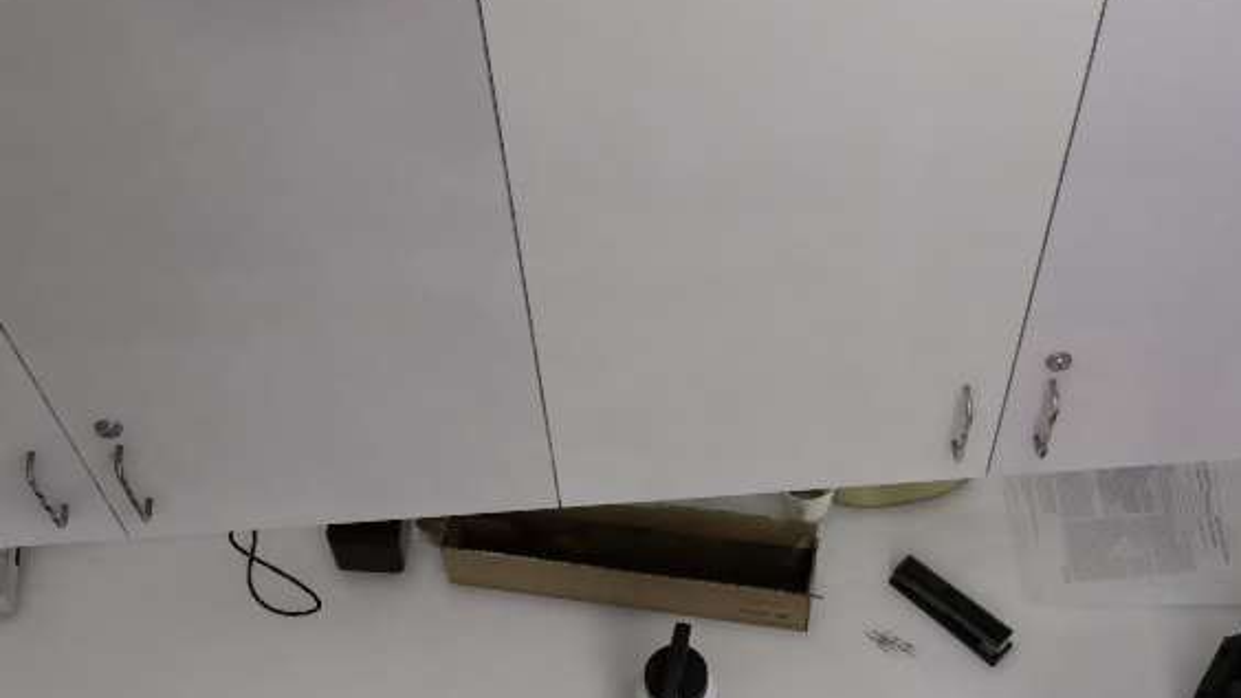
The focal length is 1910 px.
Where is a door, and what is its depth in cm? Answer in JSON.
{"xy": [714, 208], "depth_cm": 149.8}
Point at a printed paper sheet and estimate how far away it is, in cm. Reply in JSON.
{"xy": [1206, 555], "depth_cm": 239.6}
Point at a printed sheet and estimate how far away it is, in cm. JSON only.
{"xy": [1235, 485], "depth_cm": 244.1}
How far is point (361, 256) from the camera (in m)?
1.519
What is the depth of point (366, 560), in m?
2.360
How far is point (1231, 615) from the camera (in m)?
2.361
